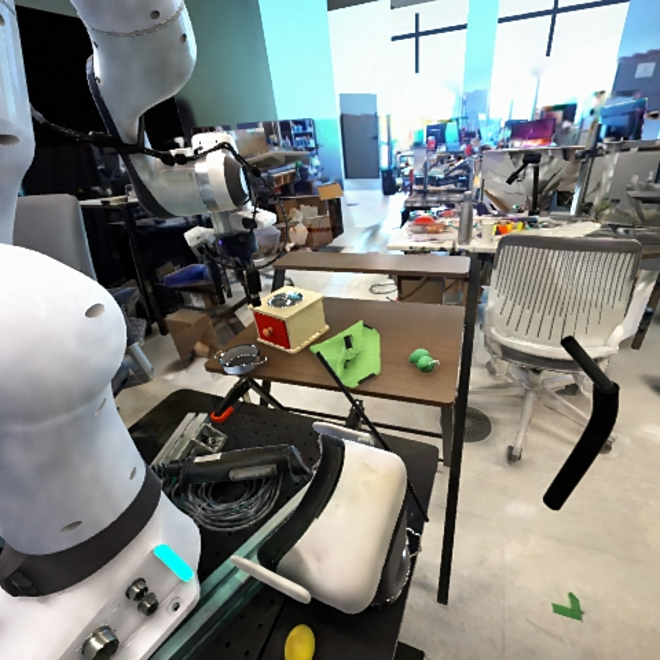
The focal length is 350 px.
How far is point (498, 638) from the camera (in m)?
0.940
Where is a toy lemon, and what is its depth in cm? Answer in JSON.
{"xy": [300, 642], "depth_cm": 36.5}
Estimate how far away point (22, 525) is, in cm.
27.0
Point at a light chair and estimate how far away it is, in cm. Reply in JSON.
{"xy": [520, 308], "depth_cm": 124.0}
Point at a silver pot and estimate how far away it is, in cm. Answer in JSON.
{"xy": [249, 352], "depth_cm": 91.7}
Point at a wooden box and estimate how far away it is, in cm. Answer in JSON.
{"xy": [275, 330], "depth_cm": 91.0}
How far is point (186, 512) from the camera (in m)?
0.522
